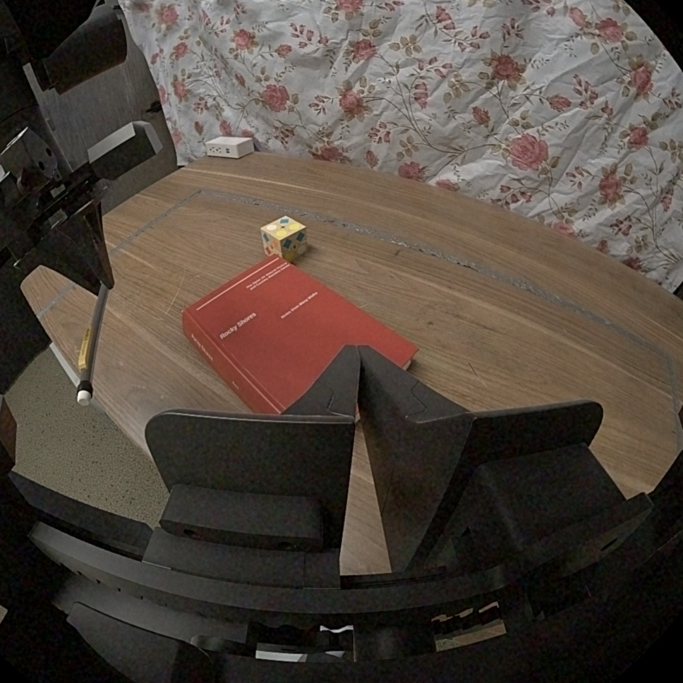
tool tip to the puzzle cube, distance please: 0.373 m
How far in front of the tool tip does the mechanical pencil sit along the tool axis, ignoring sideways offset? 0.055 m
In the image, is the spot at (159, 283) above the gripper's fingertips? yes
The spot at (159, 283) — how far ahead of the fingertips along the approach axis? 0.350 m
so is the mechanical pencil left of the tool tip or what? yes
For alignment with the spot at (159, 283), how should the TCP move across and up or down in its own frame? left 0.274 m and down 0.069 m
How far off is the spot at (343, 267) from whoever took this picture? 0.466 m
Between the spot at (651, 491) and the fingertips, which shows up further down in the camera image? the spot at (651, 491)
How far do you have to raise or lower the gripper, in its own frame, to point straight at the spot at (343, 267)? down 0.053 m
